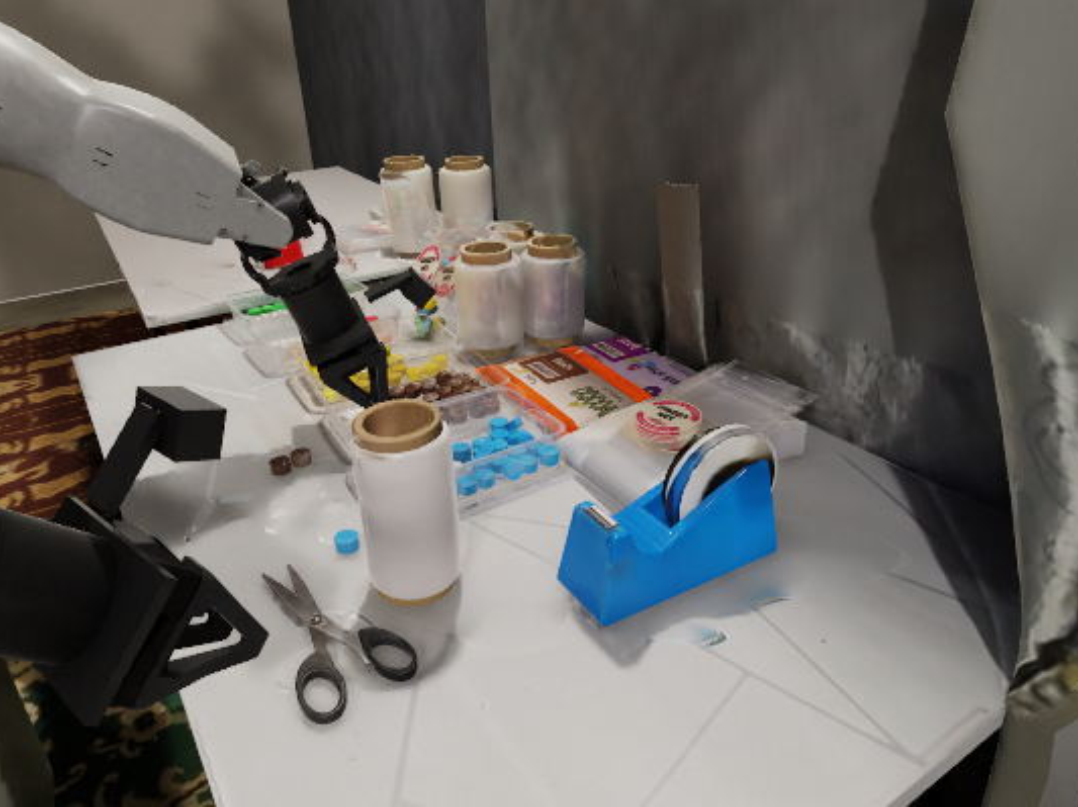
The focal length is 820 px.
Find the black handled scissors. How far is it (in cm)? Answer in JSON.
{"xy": [365, 640], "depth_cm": 54.5}
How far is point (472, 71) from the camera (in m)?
1.537
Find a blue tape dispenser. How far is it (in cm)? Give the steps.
Location: (700, 541)
Edge pixels: (558, 572), (776, 475)
Size in the image = √((776 - 558)² + (572 - 475)²) = 239 px
True size ≈ 17.4 cm
Distance from the camera = focal length × true size / size in the image = 820 × 17.4 / 239 = 59.7 cm
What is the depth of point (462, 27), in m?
1.527
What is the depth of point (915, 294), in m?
0.666
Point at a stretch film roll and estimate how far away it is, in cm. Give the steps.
Location: (559, 255)
Edge pixels: (552, 235), (552, 347)
Size in the image = 347 - 235 = 112 px
True size ≈ 13.7 cm
Distance from the camera = focal length × true size / size in the image = 820 × 13.7 / 112 = 100.3 cm
